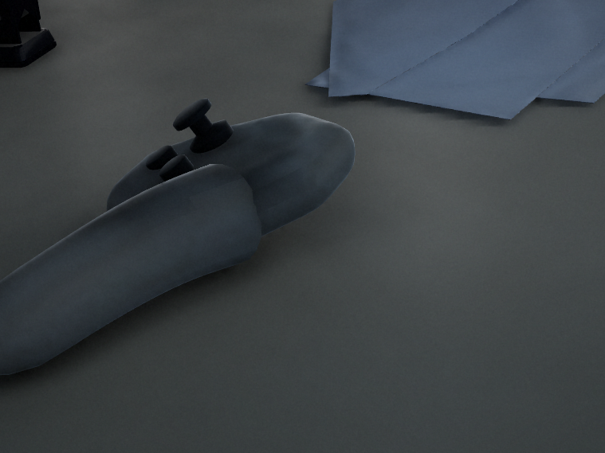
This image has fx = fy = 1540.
### From where this photo was taken, how far away is the white paper sheets at (x=544, y=17)?
67.4 cm

### For this photo, is the spot at pixel (x=365, y=134) or the spot at pixel (x=515, y=298) closer to the camera?
the spot at pixel (x=515, y=298)

### How far off is the spot at pixel (x=567, y=322) from whoever took this picture?
44.0 cm

### Calculate the distance from the white paper sheets at (x=544, y=17) to the grey game controller at (x=17, y=327).
32.0 cm

